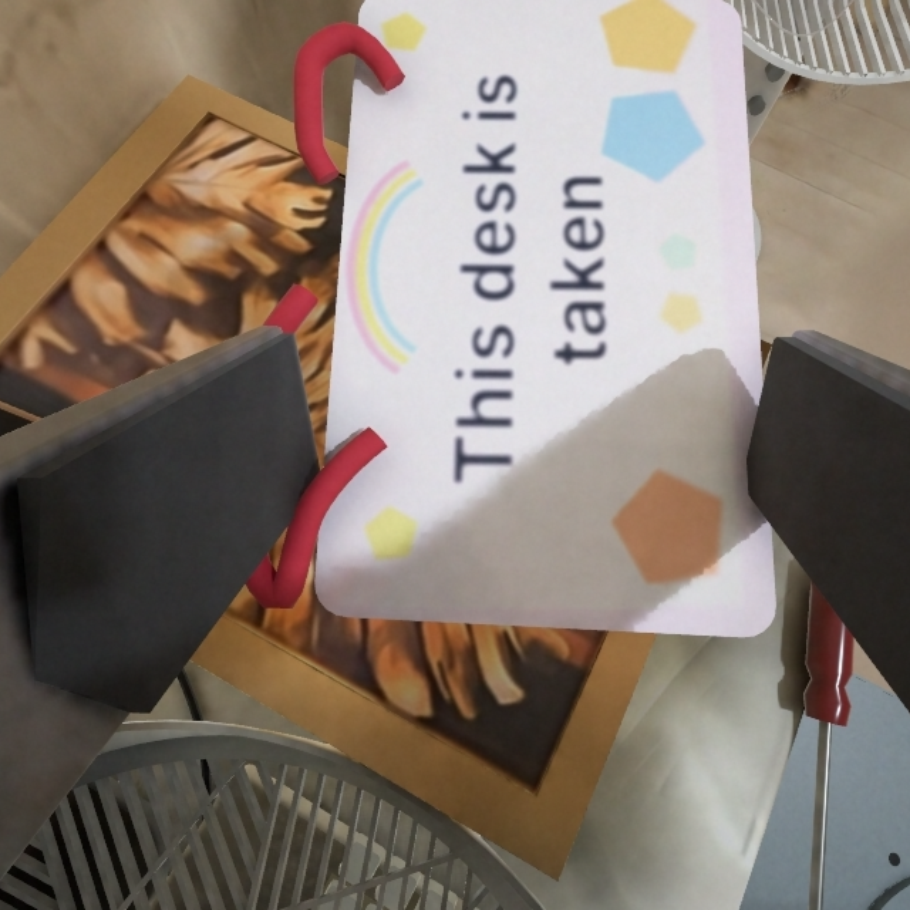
Operator: What side-to-side motion aligns the claw with the red screwdriver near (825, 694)?
Robot: 14.9 centimeters to the right.
Operator: Give the along-axis distance from the fingertip plane to the red screwdriver.
Robot: ~9.5 centimeters.
